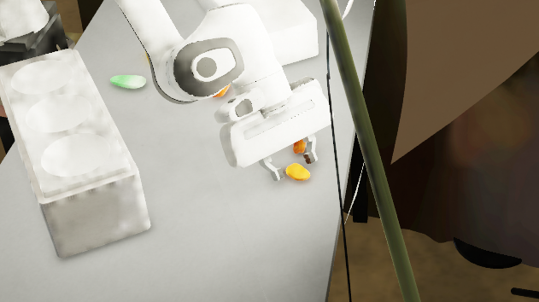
- the white box located at <92, 199> measured width: 0.15 m.
